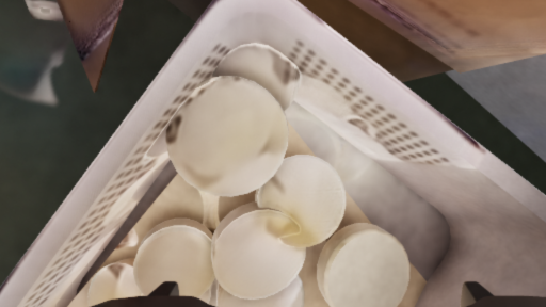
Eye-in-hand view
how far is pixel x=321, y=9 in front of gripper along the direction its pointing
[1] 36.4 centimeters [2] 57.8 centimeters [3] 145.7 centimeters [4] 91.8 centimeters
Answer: 1
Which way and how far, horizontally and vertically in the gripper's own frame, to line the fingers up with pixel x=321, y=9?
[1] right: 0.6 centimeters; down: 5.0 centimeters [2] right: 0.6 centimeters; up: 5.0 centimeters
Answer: 2
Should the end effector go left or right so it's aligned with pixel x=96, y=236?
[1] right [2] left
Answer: 2
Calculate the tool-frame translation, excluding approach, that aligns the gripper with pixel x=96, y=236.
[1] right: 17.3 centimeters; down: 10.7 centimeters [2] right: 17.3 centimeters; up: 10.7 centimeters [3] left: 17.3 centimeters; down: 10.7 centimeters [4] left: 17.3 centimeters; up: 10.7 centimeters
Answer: 3
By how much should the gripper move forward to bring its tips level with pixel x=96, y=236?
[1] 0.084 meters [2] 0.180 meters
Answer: 2
